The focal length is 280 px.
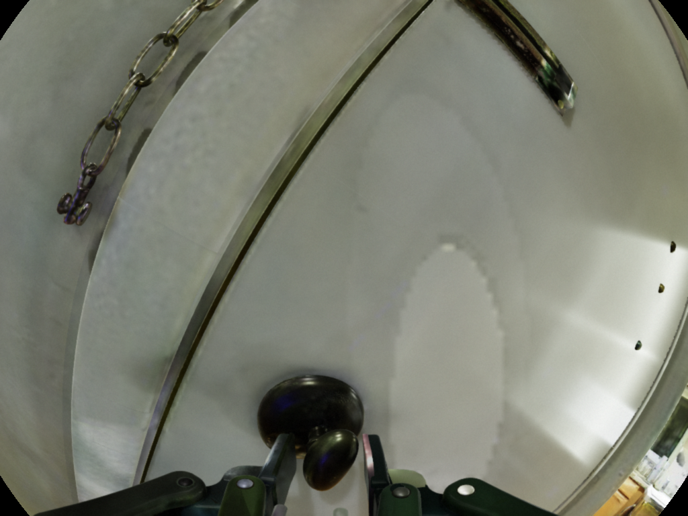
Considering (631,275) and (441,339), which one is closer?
(441,339)

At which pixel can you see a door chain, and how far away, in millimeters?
(72,206), 69 millimeters

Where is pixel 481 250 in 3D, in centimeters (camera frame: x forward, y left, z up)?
(12.3, -6.5, 0.3)

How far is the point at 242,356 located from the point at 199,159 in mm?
80

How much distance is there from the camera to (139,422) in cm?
9.5

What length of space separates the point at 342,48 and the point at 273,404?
146mm

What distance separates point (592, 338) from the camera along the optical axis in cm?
17.1

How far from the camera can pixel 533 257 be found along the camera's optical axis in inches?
5.19

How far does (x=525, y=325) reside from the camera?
5.57 inches

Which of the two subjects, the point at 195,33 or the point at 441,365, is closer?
the point at 195,33

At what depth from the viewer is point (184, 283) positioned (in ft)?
0.290

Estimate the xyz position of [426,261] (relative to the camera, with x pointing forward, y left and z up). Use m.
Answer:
(0.117, -0.036, -0.001)

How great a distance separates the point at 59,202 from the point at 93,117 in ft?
0.133

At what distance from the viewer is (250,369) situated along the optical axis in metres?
0.111

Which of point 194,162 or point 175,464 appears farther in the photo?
point 175,464

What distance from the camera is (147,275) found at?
82mm

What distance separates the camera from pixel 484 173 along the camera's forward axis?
11.5 centimetres

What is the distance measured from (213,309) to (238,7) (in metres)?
0.130
